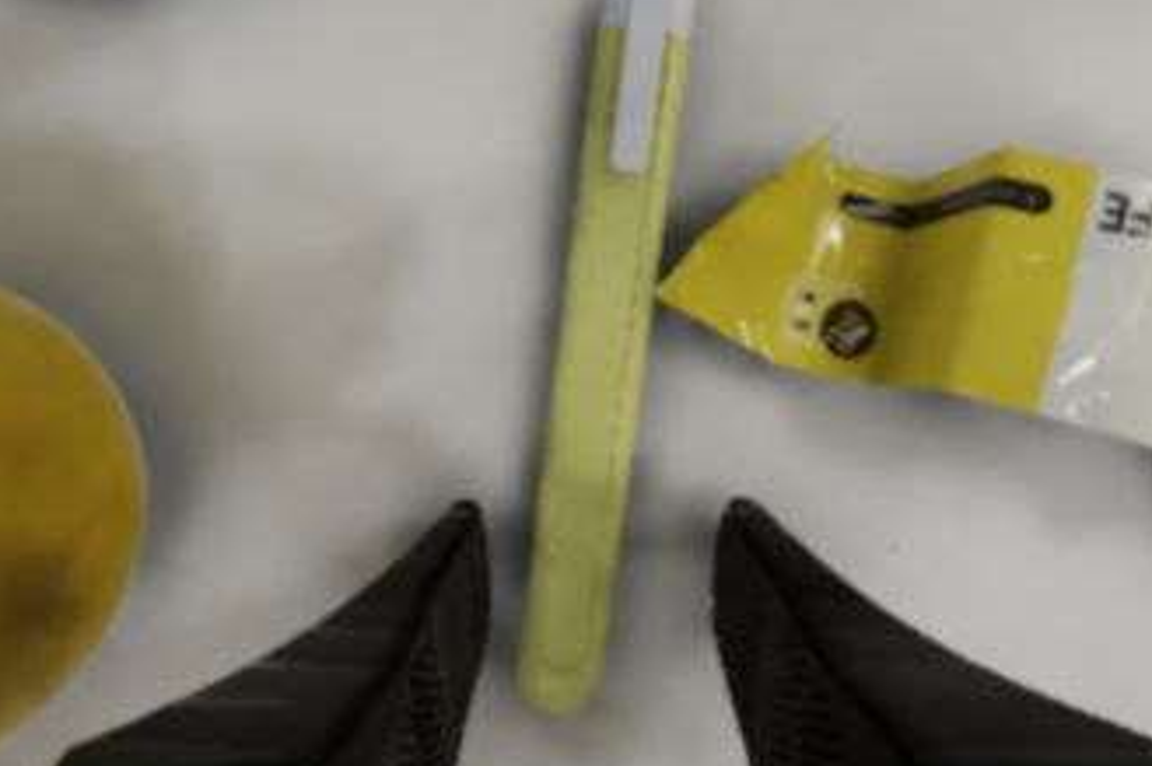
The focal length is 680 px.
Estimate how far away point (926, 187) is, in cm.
12.0
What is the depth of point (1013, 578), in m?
0.13
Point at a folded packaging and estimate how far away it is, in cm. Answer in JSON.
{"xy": [950, 274], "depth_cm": 10.7}
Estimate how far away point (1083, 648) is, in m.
0.13
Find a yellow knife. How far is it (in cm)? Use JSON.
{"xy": [600, 285], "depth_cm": 11.2}
